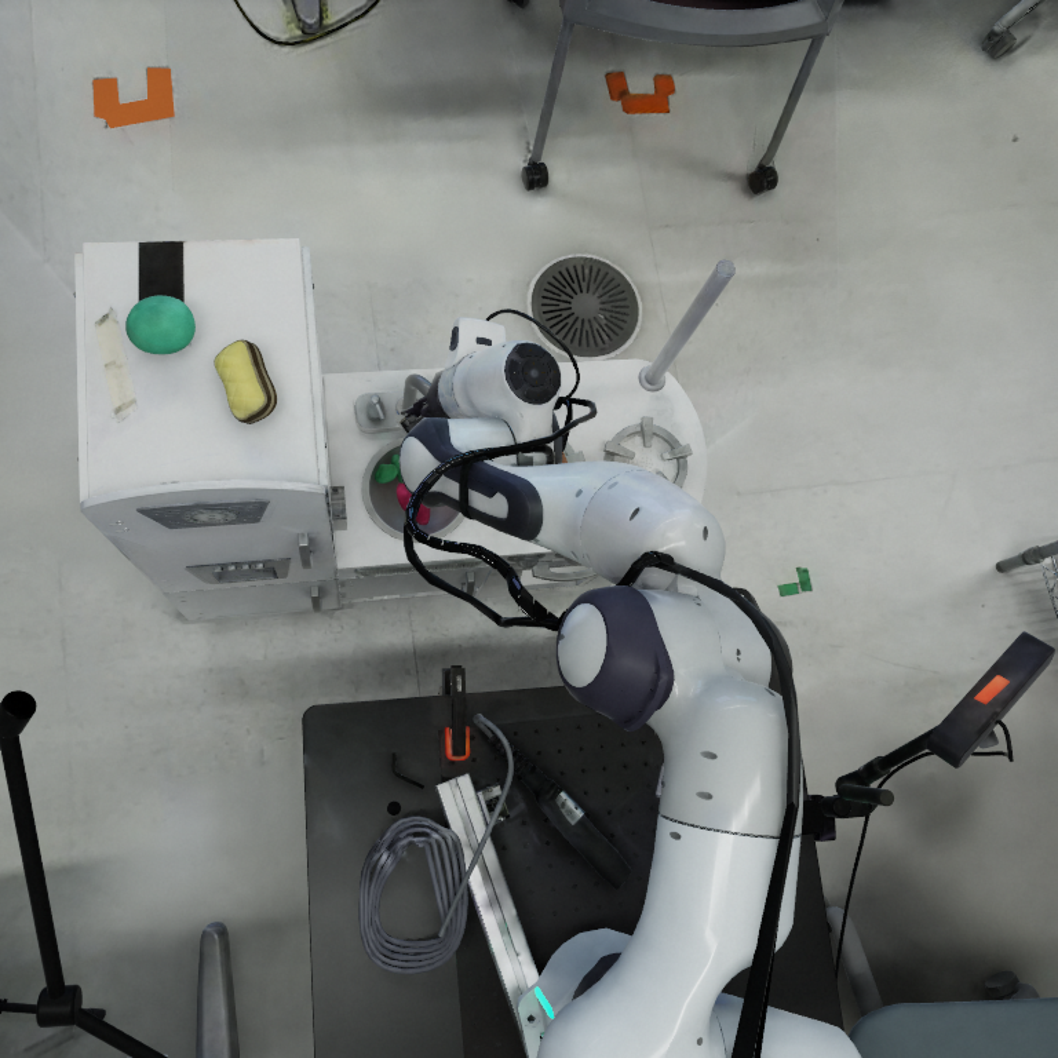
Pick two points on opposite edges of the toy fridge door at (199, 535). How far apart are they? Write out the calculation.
Actual size ≈ 25.6 cm
Opposite edges: (111, 542), (330, 525)
Size in the image = √((330 - 111)² + (542 - 525)²) = 220 px
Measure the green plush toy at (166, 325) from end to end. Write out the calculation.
Actual size ≈ 7.0 cm
Opposite edges: (125, 325), (195, 325)
Size in the image = 195 - 125 = 70 px
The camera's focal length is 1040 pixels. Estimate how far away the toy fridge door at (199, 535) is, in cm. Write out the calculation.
Depth = focal length × actual size / size in the image = 1040 × 25.6 / 220 = 121.0 cm
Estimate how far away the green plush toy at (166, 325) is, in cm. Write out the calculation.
Depth = focal length × actual size / size in the image = 1040 × 7.0 / 70 = 104.0 cm
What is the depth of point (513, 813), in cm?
119.5
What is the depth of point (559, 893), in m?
1.181
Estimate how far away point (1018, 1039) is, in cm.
147.5
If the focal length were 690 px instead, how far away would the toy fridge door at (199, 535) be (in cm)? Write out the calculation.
Depth = focal length × actual size / size in the image = 690 × 25.6 / 220 = 80.3 cm
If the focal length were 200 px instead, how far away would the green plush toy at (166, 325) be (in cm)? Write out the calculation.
Depth = focal length × actual size / size in the image = 200 × 7.0 / 70 = 20.0 cm
